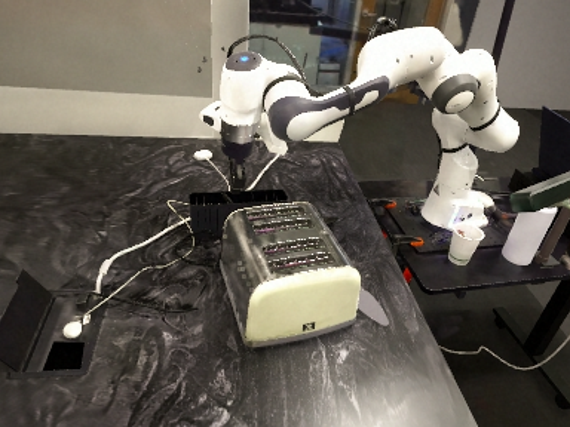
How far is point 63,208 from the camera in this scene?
1266mm

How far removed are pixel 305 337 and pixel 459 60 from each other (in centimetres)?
70.4

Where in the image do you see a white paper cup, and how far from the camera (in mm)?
(462, 257), 1309 mm

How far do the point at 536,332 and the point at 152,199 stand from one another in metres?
1.835

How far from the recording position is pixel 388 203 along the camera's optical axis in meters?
1.541

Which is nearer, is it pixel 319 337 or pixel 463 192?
pixel 319 337

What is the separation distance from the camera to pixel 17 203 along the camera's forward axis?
1.266 metres

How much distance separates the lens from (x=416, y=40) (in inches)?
35.54

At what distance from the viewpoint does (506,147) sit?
1219 mm

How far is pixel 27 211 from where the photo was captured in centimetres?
124.2

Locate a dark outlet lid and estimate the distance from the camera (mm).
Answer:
(20, 326), 885 mm

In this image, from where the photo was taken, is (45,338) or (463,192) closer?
(45,338)

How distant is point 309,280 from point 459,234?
0.623 m

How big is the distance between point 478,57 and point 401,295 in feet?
1.972

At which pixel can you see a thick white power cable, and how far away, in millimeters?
[109,261], 1043 millimeters

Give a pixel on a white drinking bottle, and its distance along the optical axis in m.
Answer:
(523, 229), 1.294 m

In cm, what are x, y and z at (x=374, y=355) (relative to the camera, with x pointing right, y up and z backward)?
(19.0, -30.0, -92.8)

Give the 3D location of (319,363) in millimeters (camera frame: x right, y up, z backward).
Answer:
(72, -308, -901)

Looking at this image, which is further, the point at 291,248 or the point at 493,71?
the point at 493,71

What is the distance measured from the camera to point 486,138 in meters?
1.215

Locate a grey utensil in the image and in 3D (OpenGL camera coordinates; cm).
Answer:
(373, 309), at (20.7, -22.4, -102.7)

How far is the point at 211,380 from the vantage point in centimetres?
85.4
